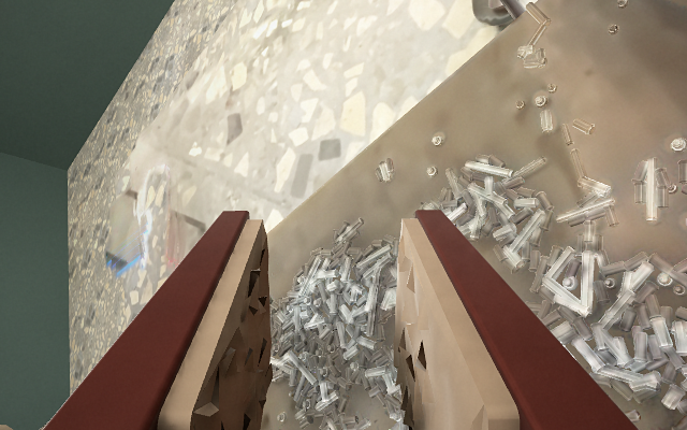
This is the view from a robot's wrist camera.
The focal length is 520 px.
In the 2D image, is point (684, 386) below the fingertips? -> Yes.
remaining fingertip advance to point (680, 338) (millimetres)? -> 50 mm.
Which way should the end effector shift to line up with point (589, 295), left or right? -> Right.
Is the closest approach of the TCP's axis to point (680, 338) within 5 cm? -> No.
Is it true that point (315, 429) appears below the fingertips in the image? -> Yes.
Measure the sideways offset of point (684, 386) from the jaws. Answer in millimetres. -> Right: 88 mm.
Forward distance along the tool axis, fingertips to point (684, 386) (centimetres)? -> 4.3 cm.
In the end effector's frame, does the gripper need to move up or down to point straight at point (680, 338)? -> Down.
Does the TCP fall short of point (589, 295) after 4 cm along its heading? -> Yes.
